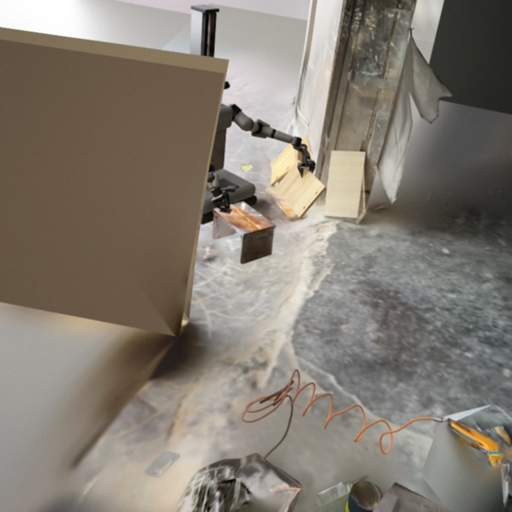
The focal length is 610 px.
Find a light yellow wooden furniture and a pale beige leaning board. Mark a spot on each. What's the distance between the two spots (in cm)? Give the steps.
Light yellow wooden furniture: at (293, 183), depth ≈ 417.9 cm
Pale beige leaning board: at (342, 191), depth ≈ 388.5 cm
Offset in the image plane ≈ 30.3 cm
Depth offset = 417.9 − 388.5 = 29.4 cm
Distance = √(offset in the image plane² + depth offset²) = √(30.3² + 29.4²) = 42.2 cm
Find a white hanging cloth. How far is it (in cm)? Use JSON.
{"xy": [413, 71], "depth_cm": 356.2}
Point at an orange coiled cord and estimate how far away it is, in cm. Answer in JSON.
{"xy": [281, 395], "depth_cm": 250.4}
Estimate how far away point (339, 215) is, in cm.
388.7
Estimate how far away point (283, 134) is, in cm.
403.5
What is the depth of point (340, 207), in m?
3.886
